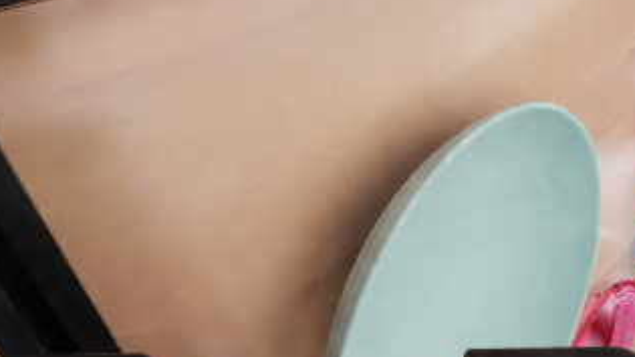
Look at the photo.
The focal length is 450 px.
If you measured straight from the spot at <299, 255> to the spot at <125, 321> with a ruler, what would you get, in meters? Roughly 0.062m.
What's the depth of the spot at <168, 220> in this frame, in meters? 0.129m or so.
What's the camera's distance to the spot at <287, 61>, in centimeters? I'd say 14.2cm.
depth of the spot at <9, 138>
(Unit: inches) Its depth is about 4.0in.
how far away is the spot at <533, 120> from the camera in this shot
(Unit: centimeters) I'd say 19.7cm.
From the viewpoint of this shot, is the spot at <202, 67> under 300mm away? Yes.
